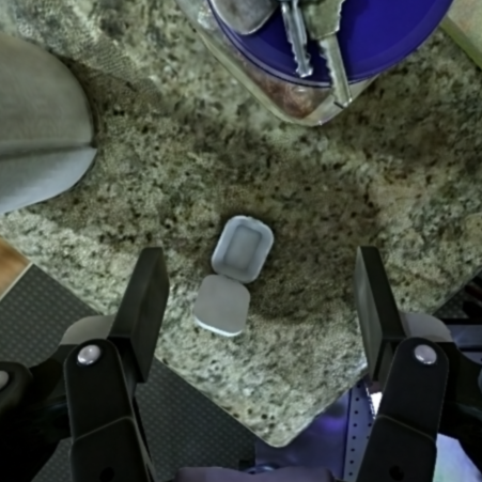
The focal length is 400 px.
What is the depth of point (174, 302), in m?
0.381
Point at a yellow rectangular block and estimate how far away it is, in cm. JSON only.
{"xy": [478, 4], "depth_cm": 30.9}
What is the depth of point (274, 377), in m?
0.405
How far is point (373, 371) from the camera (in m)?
0.110
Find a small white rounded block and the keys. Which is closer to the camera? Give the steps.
Small white rounded block: at (235, 241), depth ≈ 36.6 cm
Keys: at (321, 5), depth ≈ 16.0 cm
Depths: 16.0 < 36.6
Answer: keys
